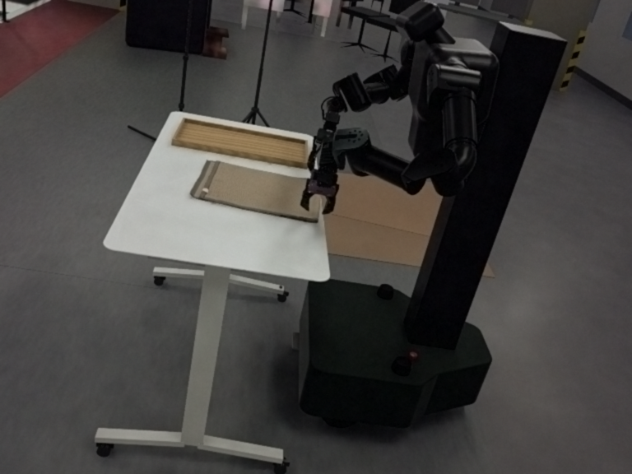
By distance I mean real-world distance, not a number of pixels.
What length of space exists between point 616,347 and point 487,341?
70.5cm

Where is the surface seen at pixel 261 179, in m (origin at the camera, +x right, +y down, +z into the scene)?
(-0.186, -0.194, 2.230)

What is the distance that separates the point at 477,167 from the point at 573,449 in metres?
1.229

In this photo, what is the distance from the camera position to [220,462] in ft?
7.053

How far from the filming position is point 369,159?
1736 mm

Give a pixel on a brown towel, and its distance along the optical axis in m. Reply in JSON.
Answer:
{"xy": [214, 181], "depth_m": 2.138}

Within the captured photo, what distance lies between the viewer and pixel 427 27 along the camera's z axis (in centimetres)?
188.1

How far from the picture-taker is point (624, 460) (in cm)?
252.4

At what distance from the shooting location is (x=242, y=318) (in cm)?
287.4

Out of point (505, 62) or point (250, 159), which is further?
point (250, 159)

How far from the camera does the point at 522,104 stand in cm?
198.6

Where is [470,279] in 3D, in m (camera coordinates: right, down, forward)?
(0.534, 0.147, 2.269)

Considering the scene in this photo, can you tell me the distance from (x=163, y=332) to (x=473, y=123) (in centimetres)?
159.1

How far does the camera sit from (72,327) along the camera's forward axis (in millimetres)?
2614

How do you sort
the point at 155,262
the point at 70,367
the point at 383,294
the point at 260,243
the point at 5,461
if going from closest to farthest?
the point at 260,243
the point at 5,461
the point at 70,367
the point at 383,294
the point at 155,262

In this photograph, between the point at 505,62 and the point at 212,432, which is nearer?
the point at 505,62

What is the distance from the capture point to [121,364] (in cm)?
247.3

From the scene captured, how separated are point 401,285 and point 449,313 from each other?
41.76 inches

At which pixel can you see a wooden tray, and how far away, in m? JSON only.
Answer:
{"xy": [218, 150], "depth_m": 2.381}
